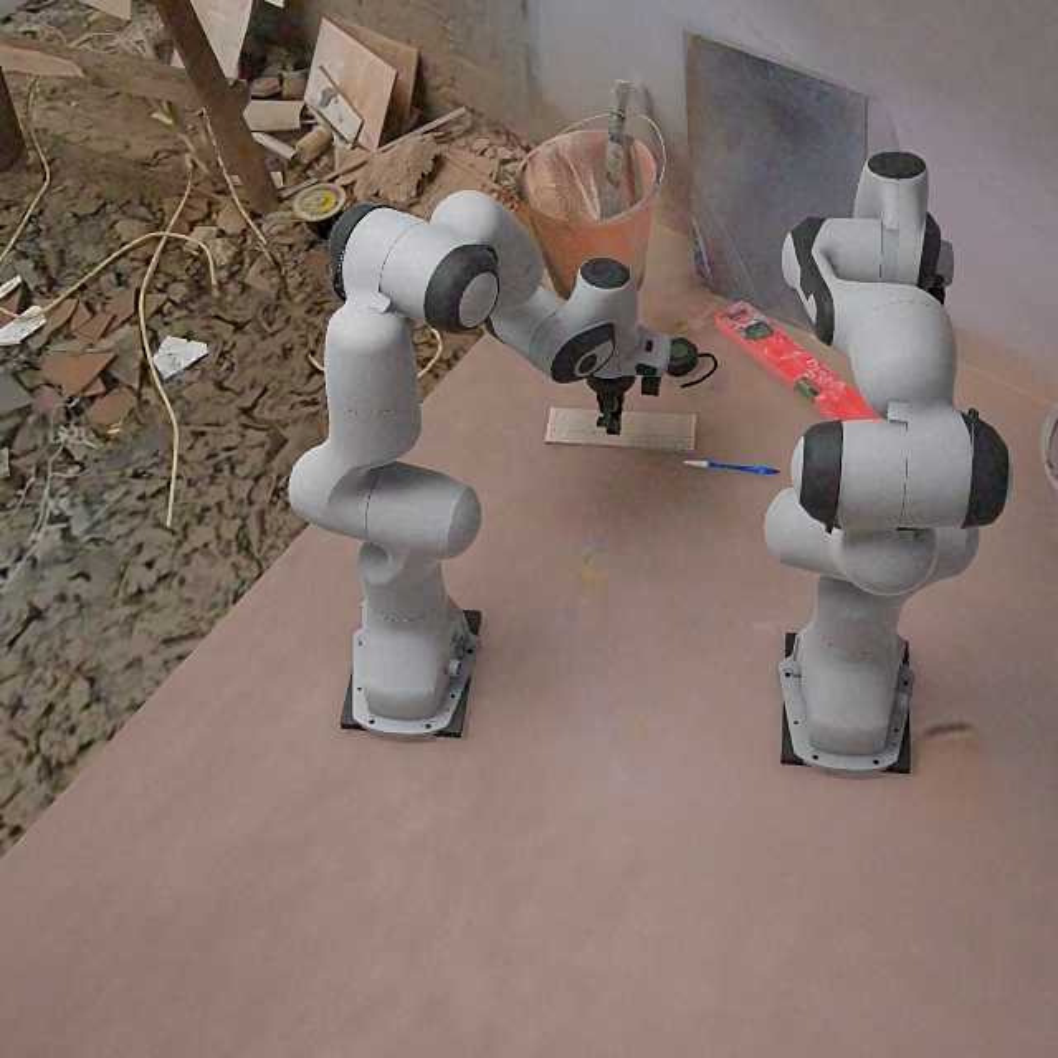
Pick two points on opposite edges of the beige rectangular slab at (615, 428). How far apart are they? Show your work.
Actual size ≈ 23.3 cm
Edge pixels: (547, 425), (694, 433)
Size in pixels = √((694 - 547)² + (433 - 425)²) = 147 px
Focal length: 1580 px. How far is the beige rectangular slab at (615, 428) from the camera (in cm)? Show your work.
Depth = focal length × actual size / size in pixels = 1580 × 23.3 / 147 = 250.4 cm
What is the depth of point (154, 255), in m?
2.81
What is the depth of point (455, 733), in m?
2.18
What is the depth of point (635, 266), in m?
2.62
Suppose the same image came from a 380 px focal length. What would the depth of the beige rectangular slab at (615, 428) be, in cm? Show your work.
Depth = focal length × actual size / size in pixels = 380 × 23.3 / 147 = 60.2 cm
